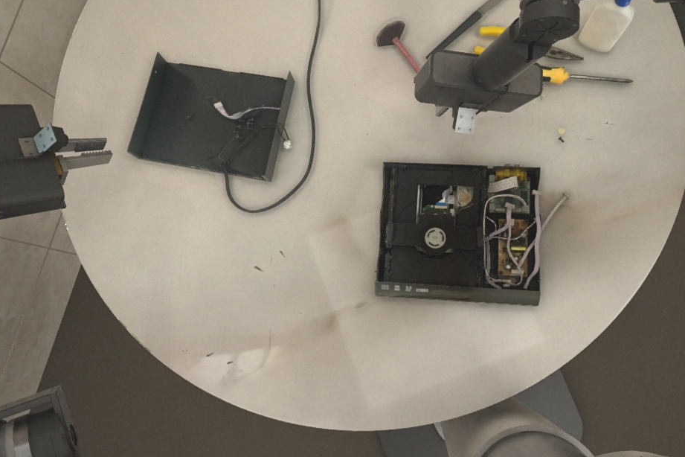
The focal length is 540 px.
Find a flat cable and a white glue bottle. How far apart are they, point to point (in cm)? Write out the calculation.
Flat cable: at (537, 264), depth: about 76.6 cm
White glue bottle: at (602, 35), depth: about 81.0 cm
Offset across the image: about 35.7 cm
Depth offset = 81.0 - 76.6 = 4.4 cm
Total distance = sqrt(offset across the image^2 + depth offset^2) = sqrt(35.7^2 + 4.4^2) = 36.0 cm
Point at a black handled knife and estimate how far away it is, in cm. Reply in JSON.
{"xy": [478, 14], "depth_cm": 87.6}
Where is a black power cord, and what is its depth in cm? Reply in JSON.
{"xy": [230, 199], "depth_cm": 85.3}
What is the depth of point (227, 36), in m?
0.919
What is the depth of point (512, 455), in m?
0.598
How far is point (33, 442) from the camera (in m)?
0.554
